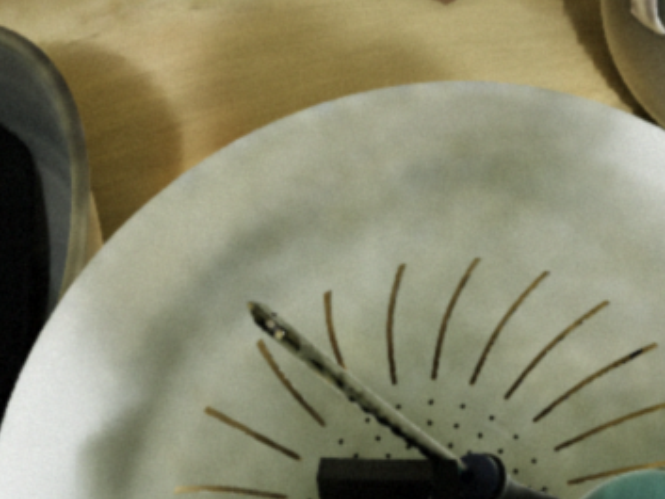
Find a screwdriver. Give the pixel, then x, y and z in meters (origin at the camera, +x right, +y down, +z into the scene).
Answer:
[485,492], at (0.050, 0.083, 0.161)

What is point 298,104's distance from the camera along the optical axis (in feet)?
1.027

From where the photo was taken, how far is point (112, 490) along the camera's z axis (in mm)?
106

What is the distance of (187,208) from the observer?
11.3 cm

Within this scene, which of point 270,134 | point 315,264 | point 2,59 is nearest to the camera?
point 270,134

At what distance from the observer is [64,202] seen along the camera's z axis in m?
0.247

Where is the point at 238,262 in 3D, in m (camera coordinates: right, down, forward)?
(-0.022, 0.003, 0.122)

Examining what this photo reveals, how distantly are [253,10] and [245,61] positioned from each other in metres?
0.048

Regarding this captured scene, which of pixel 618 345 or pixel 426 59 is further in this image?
pixel 426 59

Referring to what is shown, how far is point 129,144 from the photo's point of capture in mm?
294

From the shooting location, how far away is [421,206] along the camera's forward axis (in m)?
0.146

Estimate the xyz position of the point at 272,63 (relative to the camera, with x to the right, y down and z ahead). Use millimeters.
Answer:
(-41, -118, 323)

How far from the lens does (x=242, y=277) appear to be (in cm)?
12.7

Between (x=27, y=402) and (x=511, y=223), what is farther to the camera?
(x=511, y=223)

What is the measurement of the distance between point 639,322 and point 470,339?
7.7cm

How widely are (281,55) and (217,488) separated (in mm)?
257

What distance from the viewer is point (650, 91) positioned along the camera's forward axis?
289 millimetres

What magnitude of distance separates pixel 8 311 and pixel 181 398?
0.503 feet
